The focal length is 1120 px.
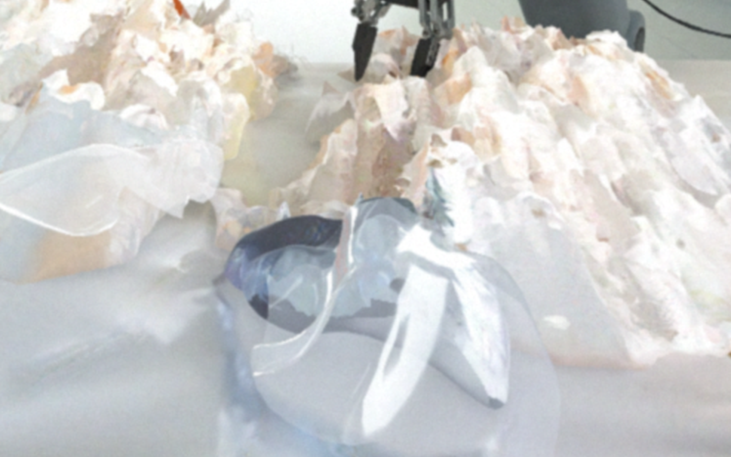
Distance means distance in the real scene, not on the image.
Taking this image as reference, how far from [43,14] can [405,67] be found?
44.2cm

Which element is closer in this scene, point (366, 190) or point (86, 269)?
point (86, 269)

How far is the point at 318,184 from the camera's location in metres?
0.916

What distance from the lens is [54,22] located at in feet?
3.134

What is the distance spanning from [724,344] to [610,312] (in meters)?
0.077

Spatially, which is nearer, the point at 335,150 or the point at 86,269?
the point at 86,269

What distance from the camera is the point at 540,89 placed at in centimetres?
97.0

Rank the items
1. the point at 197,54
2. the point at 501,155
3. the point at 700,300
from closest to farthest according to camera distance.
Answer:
the point at 700,300 < the point at 501,155 < the point at 197,54

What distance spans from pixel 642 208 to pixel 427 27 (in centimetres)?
34.7

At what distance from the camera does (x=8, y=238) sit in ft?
2.577

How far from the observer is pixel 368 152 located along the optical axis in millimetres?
913

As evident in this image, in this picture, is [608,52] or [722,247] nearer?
[722,247]

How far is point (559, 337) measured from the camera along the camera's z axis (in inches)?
28.40

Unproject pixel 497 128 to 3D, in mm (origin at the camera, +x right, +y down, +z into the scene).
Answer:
(104, -79, 891)

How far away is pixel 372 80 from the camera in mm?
1235

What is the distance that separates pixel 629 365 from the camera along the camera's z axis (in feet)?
2.357

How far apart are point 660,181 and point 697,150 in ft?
0.219

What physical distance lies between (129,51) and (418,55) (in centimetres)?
31.1

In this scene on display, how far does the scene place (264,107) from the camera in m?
1.136

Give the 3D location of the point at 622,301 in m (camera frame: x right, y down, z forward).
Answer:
(0.174, 0.050, 0.774)

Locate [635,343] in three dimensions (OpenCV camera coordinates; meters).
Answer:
(0.175, 0.075, 0.740)

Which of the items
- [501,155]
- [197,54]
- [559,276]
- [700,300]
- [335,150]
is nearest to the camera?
[559,276]

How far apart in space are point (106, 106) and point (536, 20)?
1.193 m
